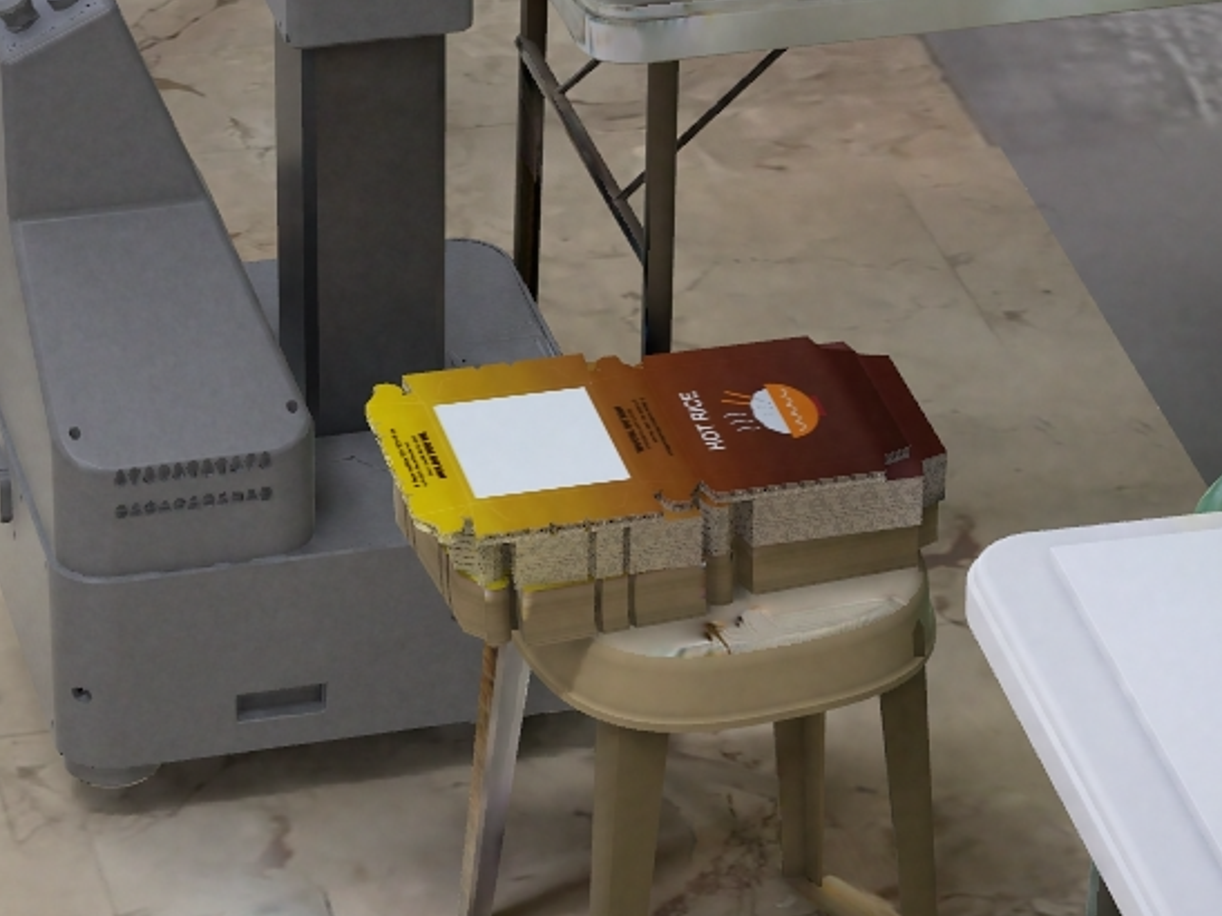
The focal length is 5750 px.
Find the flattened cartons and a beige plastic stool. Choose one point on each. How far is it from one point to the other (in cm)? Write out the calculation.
Flattened cartons: pixel (510, 463), depth ≈ 429.8 cm
Beige plastic stool: pixel (800, 649), depth ≈ 429.1 cm
Gap in the image plane ≈ 25.7 cm
Depth gap = 429.8 - 429.1 = 0.7 cm
Total distance = √(gap in the image plane² + depth gap²) = √(25.7² + 0.7²) = 25.7 cm
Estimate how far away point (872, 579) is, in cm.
435.7
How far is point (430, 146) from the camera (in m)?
4.787
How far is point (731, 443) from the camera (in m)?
4.328
